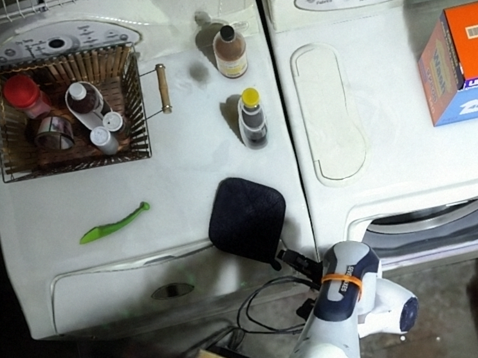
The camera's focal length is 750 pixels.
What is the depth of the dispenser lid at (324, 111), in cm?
172.7
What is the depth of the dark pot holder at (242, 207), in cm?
167.0
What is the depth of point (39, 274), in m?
1.670
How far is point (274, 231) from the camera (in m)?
1.673
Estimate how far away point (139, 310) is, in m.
1.728
